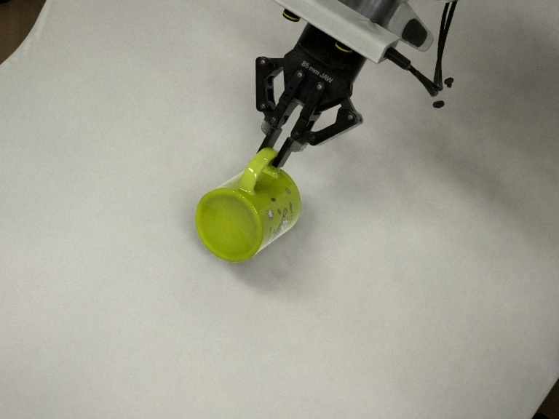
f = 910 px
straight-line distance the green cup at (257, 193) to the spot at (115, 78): 30.3 centimeters.
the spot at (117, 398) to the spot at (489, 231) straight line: 47.2 centimeters.
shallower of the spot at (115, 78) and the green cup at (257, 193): The green cup at (257, 193).
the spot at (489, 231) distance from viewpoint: 108.6 centimeters.
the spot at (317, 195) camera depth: 110.1 centimeters.
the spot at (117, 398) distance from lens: 99.4 centimeters.
